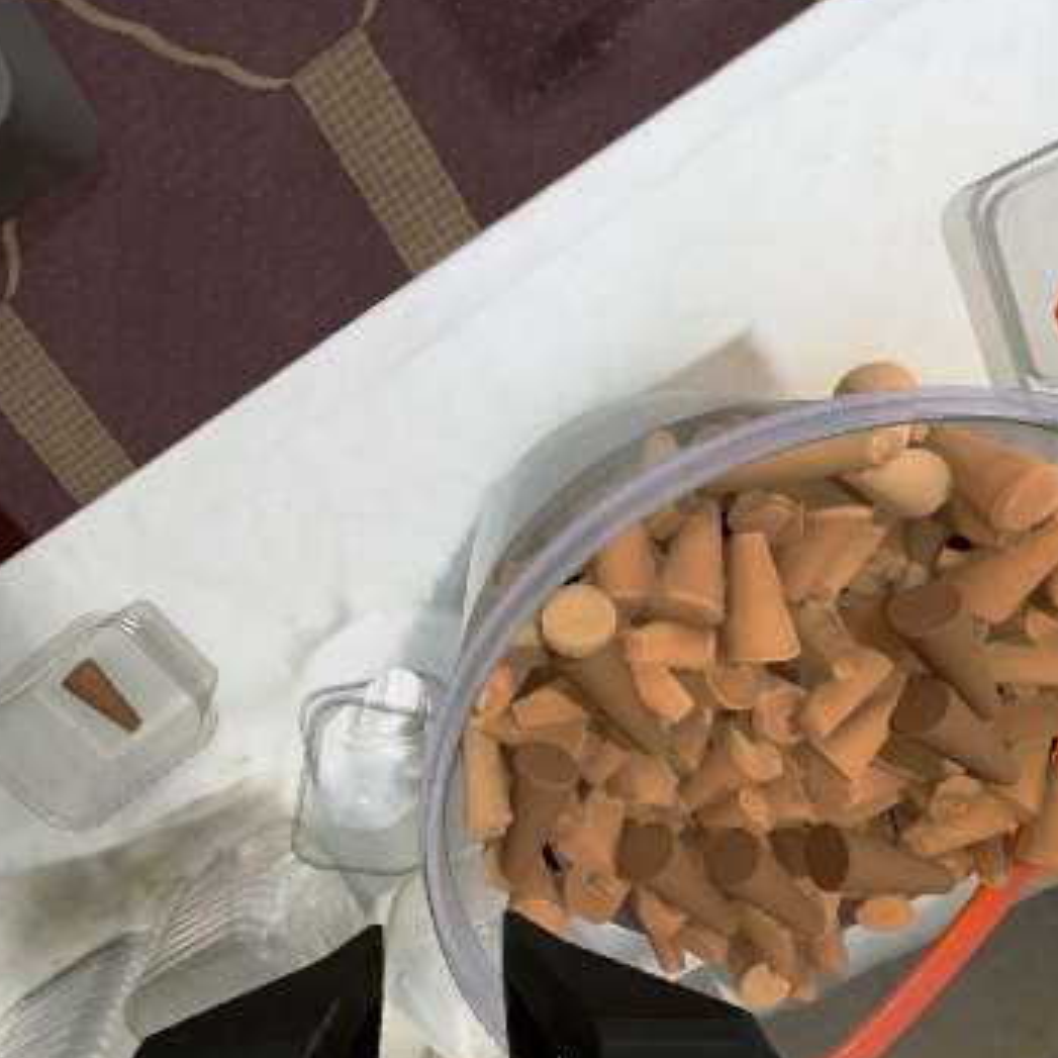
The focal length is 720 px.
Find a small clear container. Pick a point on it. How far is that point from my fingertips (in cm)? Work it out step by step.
Where the fingertips would meet: at (442, 948), depth ~ 14.8 cm
Small clear container: at (77, 744), depth ~ 35.0 cm
Ahead = object depth - fingertip depth = 35.0 - 14.8 = 20.2 cm
Right of the fingertips ~ -17.6 cm
Down from the fingertips ~ 1.6 cm
Distance = sqrt(ahead**2 + right**2 + down**2) = sqrt(20.2**2 + (-17.6)**2 + 1.6**2) = 26.8 cm
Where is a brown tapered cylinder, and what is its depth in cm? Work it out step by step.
Location: (535, 813)
Opposite edges: (534, 863), (548, 742)
Apparent span = sqrt((548 - 534)**2 + (863 - 742)**2) = 122 px
Physical span ~ 3.3 cm
Depth = focal length * physical span / apparent span = 720 * 3.3 / 122 = 19.5 cm
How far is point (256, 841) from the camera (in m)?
0.361
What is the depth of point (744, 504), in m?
0.171
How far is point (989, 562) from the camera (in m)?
0.174
